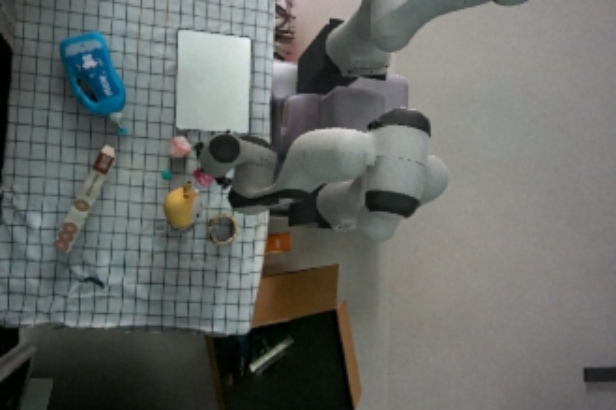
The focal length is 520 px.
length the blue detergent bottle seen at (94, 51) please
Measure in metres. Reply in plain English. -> Estimated 0.22 m.
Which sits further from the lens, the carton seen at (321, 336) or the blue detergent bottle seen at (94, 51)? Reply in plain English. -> The carton is farther.
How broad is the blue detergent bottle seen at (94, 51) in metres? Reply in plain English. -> That'd be about 0.13 m.
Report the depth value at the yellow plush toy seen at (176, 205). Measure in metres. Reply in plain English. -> Depth: 1.40 m.
